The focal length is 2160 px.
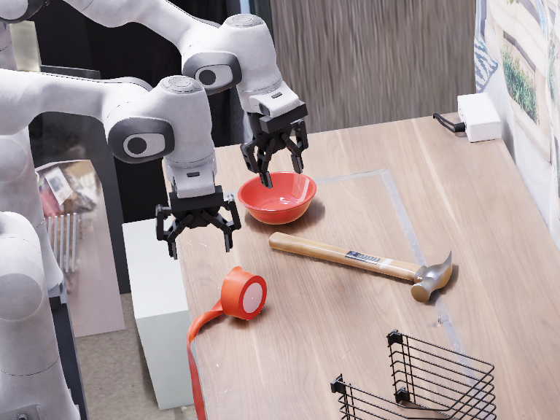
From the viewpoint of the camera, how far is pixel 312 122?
612.8 cm

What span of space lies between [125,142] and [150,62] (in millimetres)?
2346

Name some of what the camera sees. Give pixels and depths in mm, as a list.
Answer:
- black wire rack (340, 389): 3676 mm
- white box (477, 113): 4683 mm
- red bowl (295, 201): 4514 mm
- hammer (429, 274): 4160 mm
- orange-red cylinder (233, 300): 4104 mm

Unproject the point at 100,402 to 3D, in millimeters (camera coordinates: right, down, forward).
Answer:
(-456, 489, 5501)

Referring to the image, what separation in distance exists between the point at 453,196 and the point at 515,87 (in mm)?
259

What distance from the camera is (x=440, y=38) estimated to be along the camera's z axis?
6.05 metres

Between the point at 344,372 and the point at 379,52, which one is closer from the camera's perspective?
the point at 344,372

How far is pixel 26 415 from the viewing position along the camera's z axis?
3792 mm

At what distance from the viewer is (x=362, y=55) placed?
6046mm

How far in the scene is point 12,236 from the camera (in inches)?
145.55

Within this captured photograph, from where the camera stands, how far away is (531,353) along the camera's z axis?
12.963 feet

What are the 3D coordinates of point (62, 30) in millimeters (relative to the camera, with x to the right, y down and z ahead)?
(-587, -484, 5823)

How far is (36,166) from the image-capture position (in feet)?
18.74

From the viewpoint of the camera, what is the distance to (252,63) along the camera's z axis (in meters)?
4.03

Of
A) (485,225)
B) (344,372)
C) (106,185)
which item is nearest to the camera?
(344,372)

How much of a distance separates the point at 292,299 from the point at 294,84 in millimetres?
1941

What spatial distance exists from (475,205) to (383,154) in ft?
1.03

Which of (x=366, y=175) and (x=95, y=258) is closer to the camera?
(x=366, y=175)
